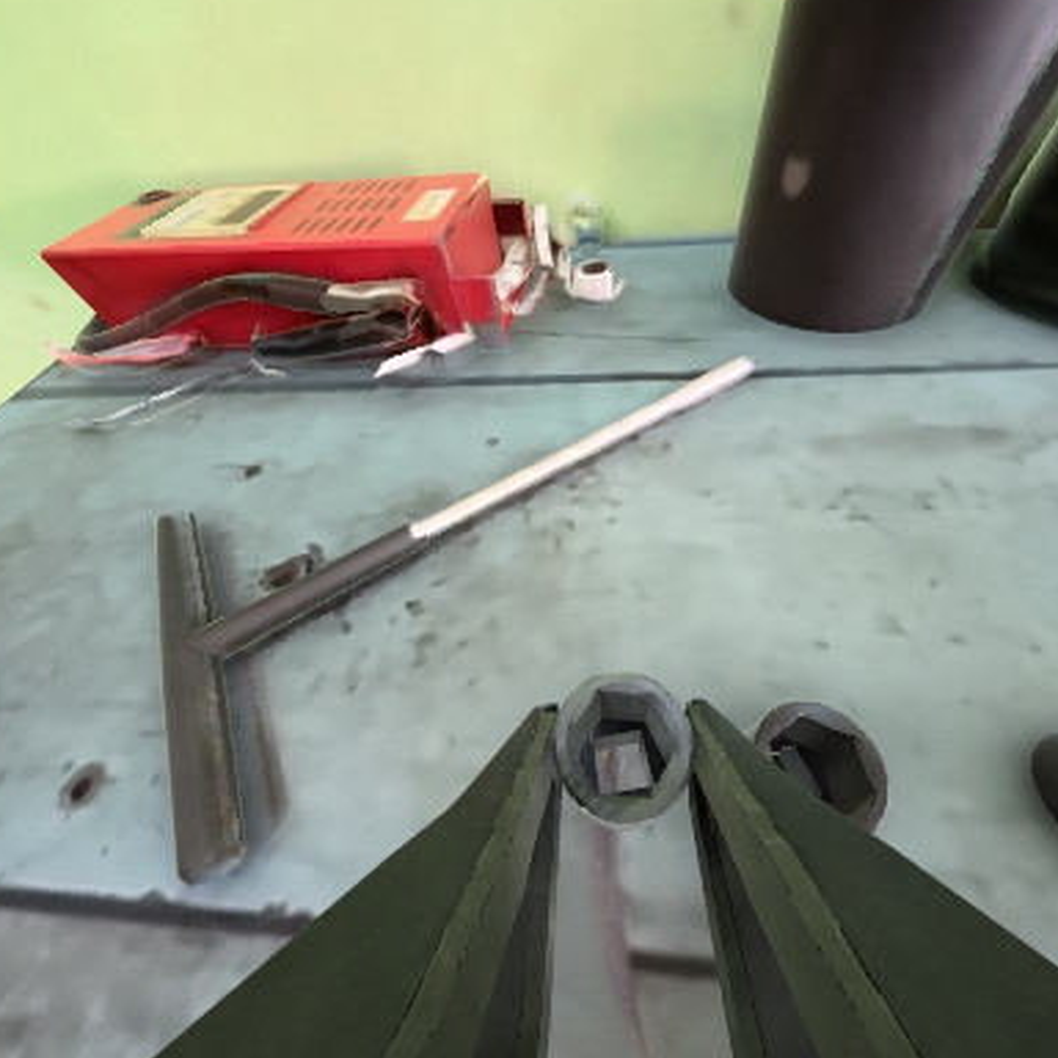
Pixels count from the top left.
1. Find the true width of the grey socket at pixel column 624, row 723.
A: 1.9 inches
B: 1.0 inches
B
2. Is the red battery charger at pixel column 442, row 246 or the black cylinder the nearer one?
A: the black cylinder
B: the red battery charger
A
3. From this vantage point, how far off is the grey socket at pixel column 624, row 723?
A: 15.9 inches
B: 3.8 inches
C: 7.8 inches
B
